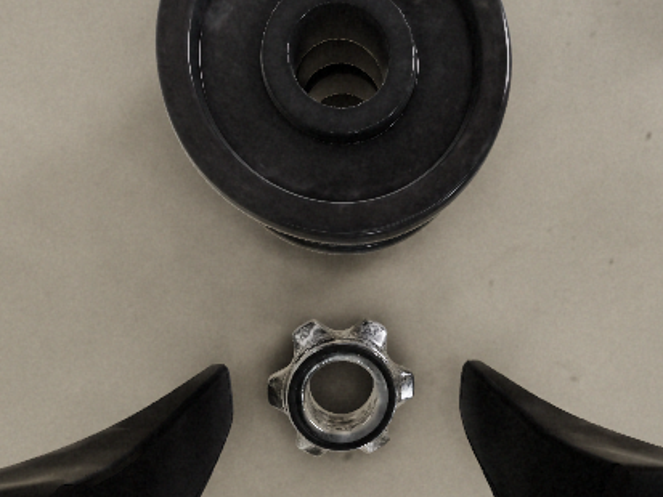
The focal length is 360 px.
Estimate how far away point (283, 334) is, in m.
0.138
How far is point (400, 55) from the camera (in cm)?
9.1
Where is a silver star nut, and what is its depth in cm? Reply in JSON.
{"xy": [304, 414], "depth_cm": 12.3}
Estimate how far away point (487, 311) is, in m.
0.143
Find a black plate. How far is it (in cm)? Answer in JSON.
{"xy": [256, 121], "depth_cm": 9.4}
